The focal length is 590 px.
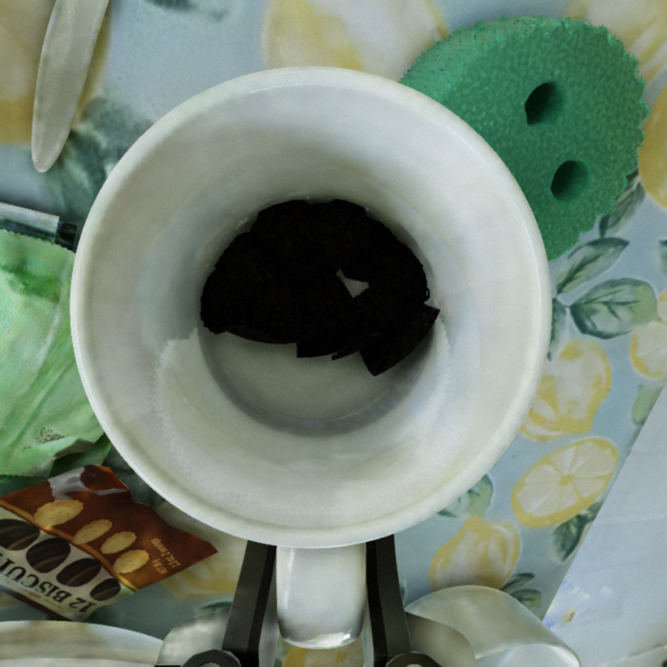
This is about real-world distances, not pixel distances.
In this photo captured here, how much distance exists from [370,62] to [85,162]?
114 millimetres

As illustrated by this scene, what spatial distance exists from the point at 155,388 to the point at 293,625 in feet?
0.184

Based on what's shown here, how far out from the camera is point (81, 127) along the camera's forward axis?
0.680ft

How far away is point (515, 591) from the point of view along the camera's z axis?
0.432 m

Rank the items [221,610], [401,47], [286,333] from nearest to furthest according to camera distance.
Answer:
1. [221,610]
2. [286,333]
3. [401,47]

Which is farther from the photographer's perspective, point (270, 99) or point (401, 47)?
point (401, 47)

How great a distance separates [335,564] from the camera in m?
0.113

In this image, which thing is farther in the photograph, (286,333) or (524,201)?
(286,333)

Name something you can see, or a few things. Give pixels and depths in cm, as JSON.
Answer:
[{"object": "white mug", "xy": [146, 241], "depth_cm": 12.2}, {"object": "knife", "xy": [48, 139], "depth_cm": 20.4}]

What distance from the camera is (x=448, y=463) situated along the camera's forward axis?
0.360 feet

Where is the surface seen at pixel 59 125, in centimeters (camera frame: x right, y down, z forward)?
(-9.5, -7.2, 20.3)

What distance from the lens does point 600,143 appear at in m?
0.229

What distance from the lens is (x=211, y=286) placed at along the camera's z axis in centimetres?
18.6

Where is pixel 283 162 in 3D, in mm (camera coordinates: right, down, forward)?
(-12, -42, 144)

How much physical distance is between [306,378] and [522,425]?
0.668 feet

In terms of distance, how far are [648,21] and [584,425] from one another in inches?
8.83

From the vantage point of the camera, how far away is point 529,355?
0.102 metres

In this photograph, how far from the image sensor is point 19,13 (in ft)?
0.613
